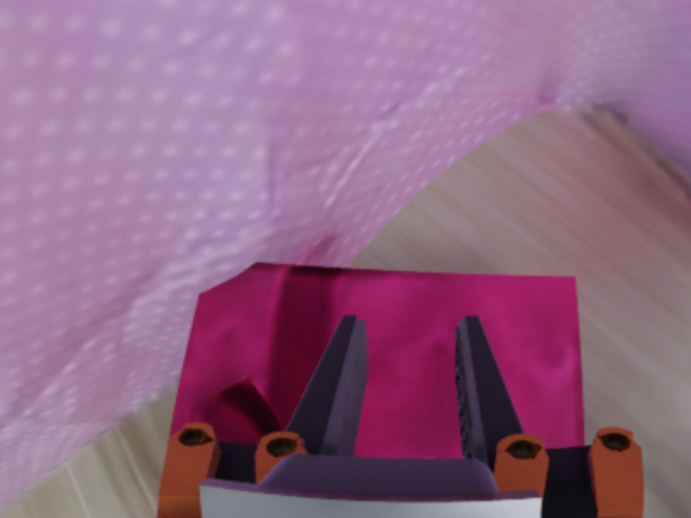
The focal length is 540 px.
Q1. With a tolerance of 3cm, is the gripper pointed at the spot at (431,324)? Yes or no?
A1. Yes.

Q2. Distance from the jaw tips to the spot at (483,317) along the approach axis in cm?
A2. Close to 3.7cm.

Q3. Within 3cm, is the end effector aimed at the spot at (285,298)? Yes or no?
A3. No.

